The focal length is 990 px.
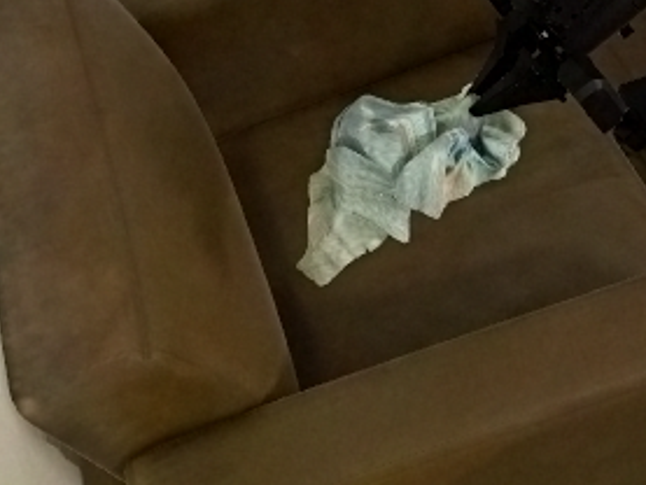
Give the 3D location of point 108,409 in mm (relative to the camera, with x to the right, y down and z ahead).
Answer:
(-182, 141, 833)

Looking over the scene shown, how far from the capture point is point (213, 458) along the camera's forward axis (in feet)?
2.942

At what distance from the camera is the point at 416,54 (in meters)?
1.452

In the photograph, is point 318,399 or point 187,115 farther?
point 187,115

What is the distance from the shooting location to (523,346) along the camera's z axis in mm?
926

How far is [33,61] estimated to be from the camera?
981mm

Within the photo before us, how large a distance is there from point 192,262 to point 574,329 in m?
0.360

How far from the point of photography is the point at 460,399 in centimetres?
90.3

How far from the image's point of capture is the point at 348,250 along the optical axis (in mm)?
856

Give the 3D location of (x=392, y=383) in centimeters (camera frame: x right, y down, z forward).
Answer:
(6.3, 13.0, 91.8)

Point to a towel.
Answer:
(381,152)

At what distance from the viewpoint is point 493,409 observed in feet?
2.940

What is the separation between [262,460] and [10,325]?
0.253 meters

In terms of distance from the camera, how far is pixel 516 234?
1.254 meters

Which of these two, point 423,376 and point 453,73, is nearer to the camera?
point 423,376

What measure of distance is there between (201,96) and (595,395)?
0.723 m

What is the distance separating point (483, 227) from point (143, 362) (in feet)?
1.957
